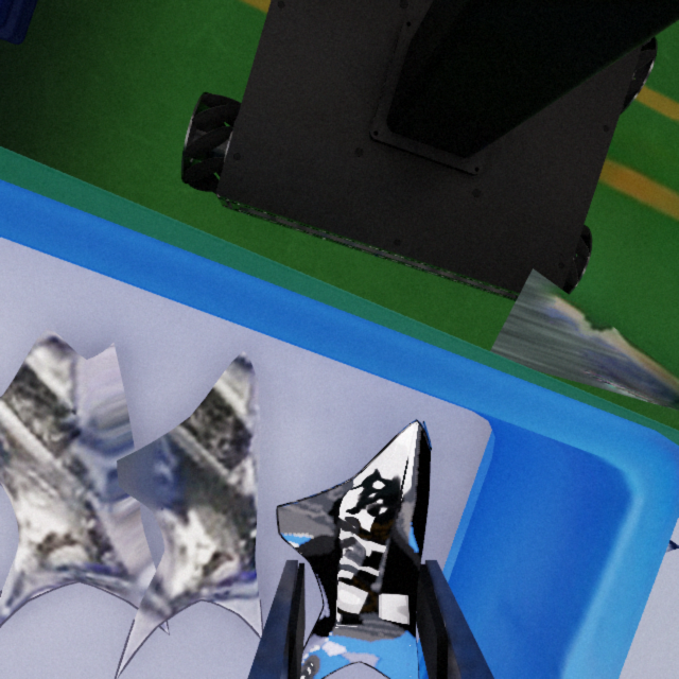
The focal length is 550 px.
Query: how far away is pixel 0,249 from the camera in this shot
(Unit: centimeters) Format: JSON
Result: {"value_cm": 20.2}
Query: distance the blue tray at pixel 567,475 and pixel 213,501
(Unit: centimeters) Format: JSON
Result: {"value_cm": 12.0}
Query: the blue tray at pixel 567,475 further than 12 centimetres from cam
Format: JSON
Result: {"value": true}
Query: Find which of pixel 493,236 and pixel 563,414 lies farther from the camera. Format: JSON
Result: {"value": "pixel 493,236"}
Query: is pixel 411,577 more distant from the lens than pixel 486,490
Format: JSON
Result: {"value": false}
